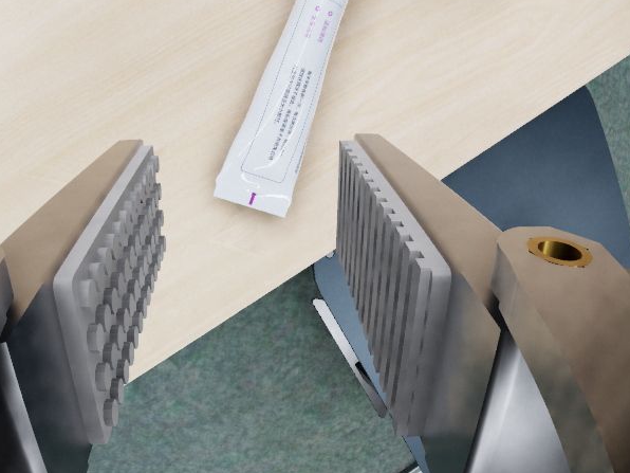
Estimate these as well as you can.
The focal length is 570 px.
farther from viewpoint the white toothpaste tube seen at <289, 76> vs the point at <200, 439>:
the point at <200, 439>
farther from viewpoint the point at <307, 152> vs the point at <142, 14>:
the point at <307, 152>
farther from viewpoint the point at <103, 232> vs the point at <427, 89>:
the point at <427, 89>
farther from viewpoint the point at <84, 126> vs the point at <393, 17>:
the point at <393, 17>
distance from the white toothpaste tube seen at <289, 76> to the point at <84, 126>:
113 mm
